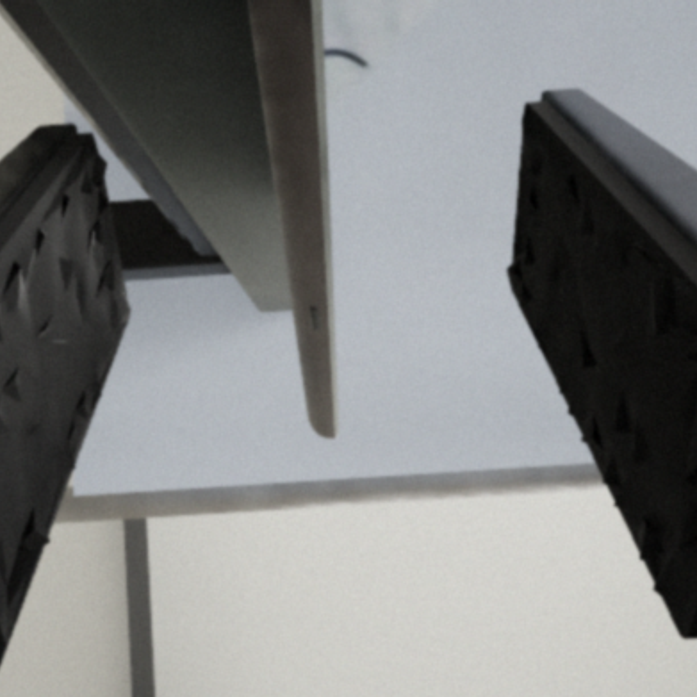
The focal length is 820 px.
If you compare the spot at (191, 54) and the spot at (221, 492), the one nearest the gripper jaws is the spot at (191, 54).
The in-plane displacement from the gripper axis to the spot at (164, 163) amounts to 3.0 centimeters to the left and 2.1 centimeters down.
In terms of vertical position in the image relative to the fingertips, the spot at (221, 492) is further down.
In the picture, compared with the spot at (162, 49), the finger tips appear lower.
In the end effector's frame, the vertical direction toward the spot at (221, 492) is down.
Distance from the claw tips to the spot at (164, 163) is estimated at 9.1 centimeters.
